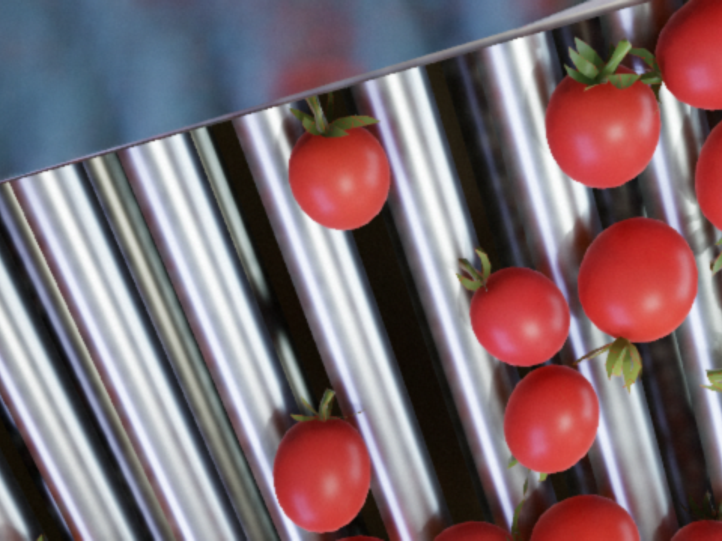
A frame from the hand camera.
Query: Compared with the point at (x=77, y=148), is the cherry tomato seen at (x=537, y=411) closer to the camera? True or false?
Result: false
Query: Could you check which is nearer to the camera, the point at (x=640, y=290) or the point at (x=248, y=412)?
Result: point at (x=640, y=290)
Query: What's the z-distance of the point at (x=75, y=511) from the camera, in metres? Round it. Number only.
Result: 0.34
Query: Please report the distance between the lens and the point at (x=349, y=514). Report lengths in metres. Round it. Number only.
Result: 0.31
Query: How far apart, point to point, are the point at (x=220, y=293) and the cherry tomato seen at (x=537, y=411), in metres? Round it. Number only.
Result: 0.09
